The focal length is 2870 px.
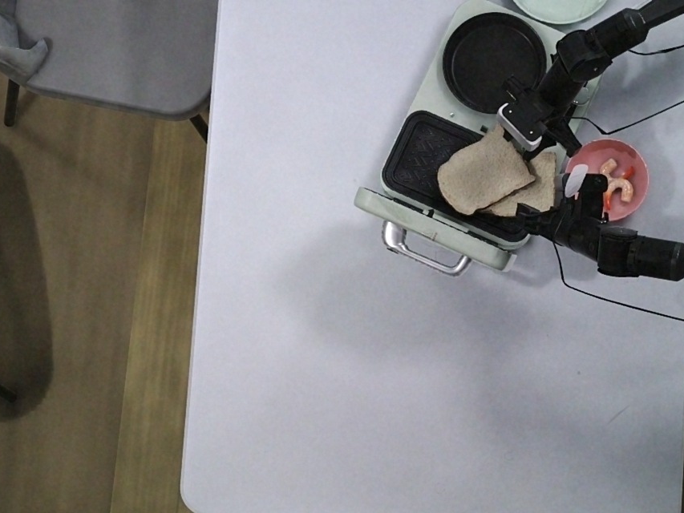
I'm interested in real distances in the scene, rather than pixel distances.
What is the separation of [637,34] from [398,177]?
49.2 centimetres

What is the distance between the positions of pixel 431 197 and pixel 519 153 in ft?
0.51

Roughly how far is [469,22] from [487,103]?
12.9 centimetres

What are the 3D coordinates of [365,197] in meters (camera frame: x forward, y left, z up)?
(4.312, -0.035, 0.089)

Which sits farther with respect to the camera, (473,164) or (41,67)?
(41,67)

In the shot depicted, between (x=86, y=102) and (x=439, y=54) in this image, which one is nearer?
(x=439, y=54)

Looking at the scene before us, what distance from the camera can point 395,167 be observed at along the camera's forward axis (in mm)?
4499

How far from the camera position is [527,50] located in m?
4.52

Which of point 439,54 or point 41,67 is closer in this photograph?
point 439,54

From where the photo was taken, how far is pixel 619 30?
13.824 ft

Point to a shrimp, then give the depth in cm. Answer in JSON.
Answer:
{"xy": [617, 183], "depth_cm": 450.3}

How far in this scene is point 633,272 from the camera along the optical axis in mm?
4116

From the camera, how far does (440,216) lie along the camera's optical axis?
446.9 centimetres

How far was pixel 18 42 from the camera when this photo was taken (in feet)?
16.12

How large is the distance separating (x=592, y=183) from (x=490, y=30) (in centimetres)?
43.1

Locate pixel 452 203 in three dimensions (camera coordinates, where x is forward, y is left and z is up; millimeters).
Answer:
(4451, -172, 82)

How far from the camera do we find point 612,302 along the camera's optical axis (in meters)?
4.30

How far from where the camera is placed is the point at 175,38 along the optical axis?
489.7cm
